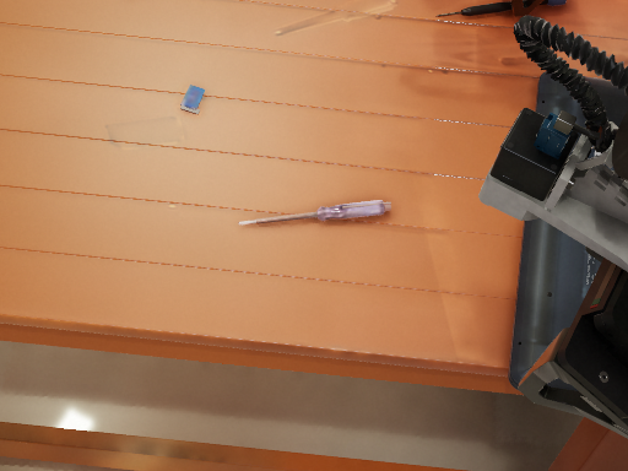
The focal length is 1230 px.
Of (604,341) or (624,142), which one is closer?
(624,142)

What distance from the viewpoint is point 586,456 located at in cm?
114.2

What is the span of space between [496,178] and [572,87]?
0.07m

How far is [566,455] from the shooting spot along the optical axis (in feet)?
4.00

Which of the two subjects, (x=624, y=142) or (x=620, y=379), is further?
(x=620, y=379)

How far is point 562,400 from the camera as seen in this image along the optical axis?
2.062ft

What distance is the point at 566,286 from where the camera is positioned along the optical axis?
39.67 inches

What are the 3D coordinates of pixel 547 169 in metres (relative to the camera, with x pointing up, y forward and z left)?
(0.030, 0.563, -0.107)

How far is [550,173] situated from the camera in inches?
22.18

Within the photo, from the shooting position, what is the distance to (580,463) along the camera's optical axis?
3.810 feet

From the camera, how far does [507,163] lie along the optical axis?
57.3 cm

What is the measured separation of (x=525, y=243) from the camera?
1.04 metres

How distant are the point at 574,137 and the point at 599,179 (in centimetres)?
2.4

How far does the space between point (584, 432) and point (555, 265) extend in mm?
219

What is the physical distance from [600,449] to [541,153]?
615mm

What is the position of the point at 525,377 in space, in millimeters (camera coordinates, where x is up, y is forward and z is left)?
(-72, 635, -108)

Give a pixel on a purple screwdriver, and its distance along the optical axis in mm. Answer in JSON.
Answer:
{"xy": [367, 211], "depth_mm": 1044}

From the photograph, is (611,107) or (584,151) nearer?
(584,151)
